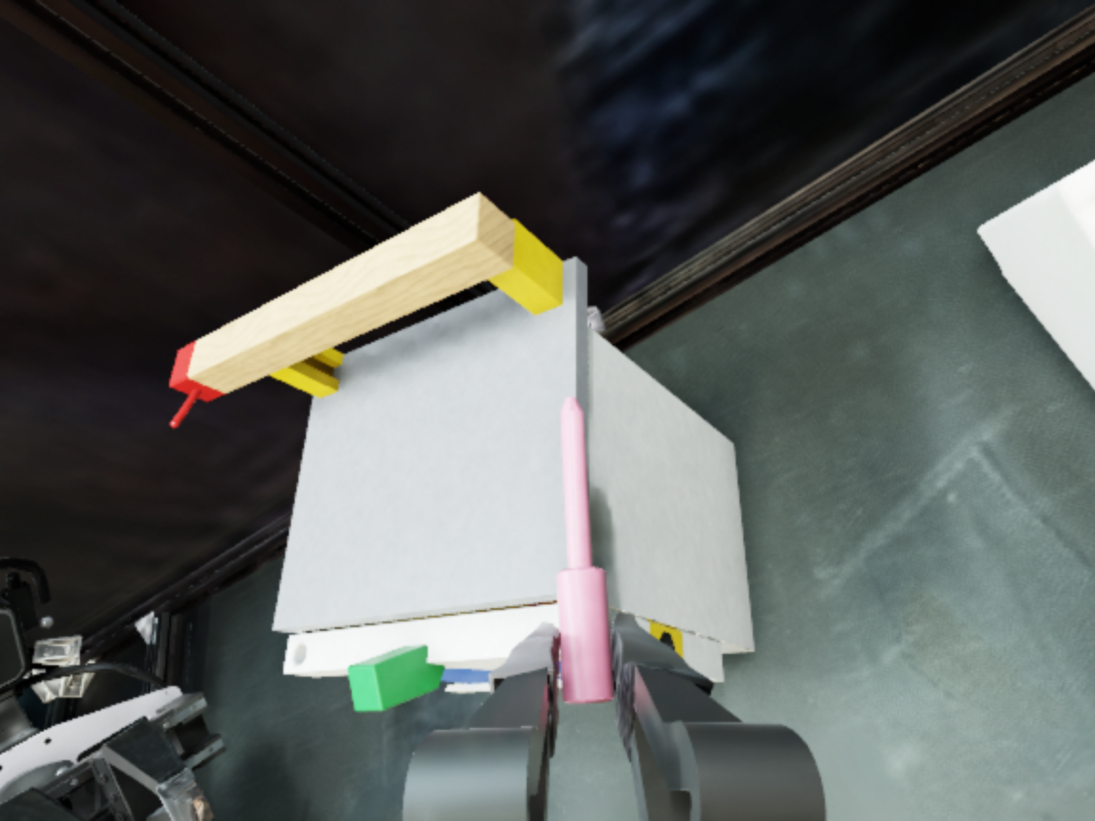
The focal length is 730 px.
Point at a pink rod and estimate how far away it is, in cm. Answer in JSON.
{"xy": [580, 586], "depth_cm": 18.2}
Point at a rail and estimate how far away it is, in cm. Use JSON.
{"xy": [240, 348], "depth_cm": 30.1}
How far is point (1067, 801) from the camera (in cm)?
25.4
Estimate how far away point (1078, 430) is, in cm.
29.2
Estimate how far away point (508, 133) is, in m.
0.336
